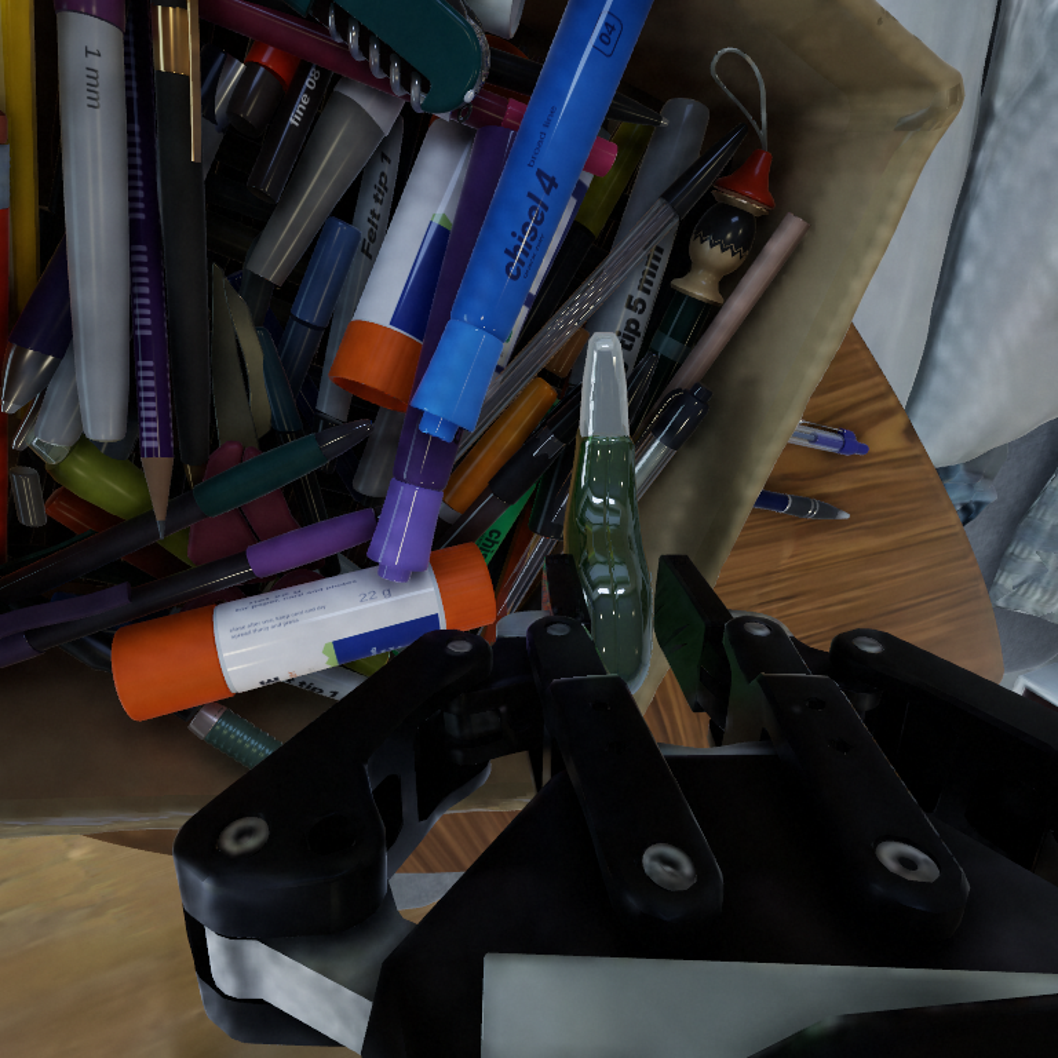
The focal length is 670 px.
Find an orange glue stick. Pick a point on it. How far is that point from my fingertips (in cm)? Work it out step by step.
Where the fingertips would meet: pixel (612, 590), depth ≈ 17.0 cm
Orange glue stick: pixel (284, 623), depth ≈ 18.5 cm
Forward = object depth - fingertip depth = 18.5 - 17.0 = 1.5 cm
Right of the fingertips ≈ -8.9 cm
Down from the fingertips ≈ 1.1 cm
Straight-line distance = √(forward² + right² + down²) = √(1.5² + (-8.9)² + 1.1²) = 9.1 cm
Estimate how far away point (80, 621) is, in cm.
17.8
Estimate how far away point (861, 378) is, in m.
0.331
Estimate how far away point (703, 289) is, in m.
0.202
